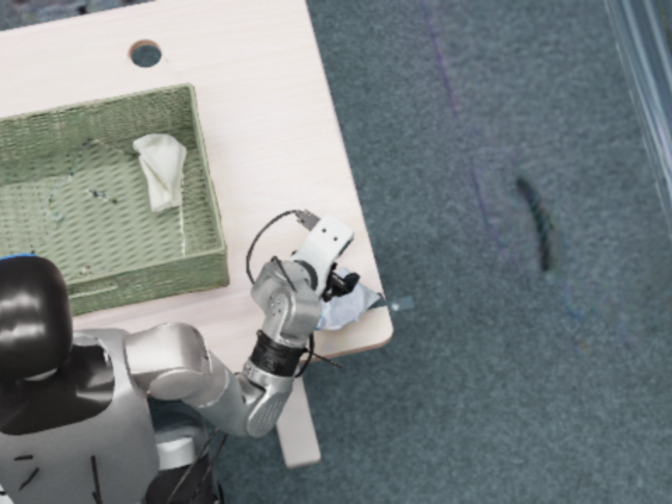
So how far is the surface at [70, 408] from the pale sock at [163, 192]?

~55 centimeters

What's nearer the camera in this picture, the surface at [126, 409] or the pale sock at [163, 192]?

the surface at [126, 409]

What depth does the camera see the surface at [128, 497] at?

~235 centimeters

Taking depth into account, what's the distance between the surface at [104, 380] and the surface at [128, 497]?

~26 centimeters

